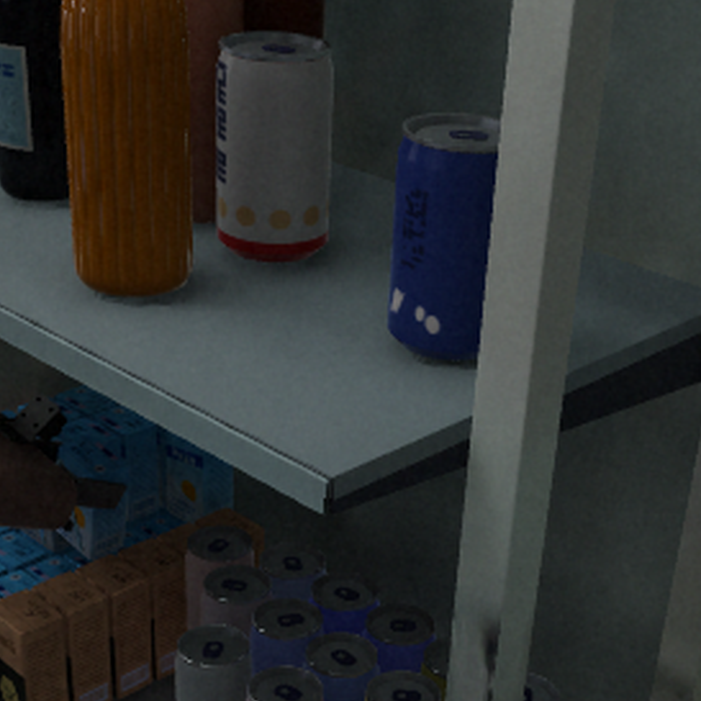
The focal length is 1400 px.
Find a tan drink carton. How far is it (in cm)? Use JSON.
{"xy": [91, 686], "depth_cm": 112.6}
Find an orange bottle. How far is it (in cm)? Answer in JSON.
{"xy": [147, 106], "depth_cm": 72.5}
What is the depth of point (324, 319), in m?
0.773
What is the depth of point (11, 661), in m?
1.077
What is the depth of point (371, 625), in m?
1.036
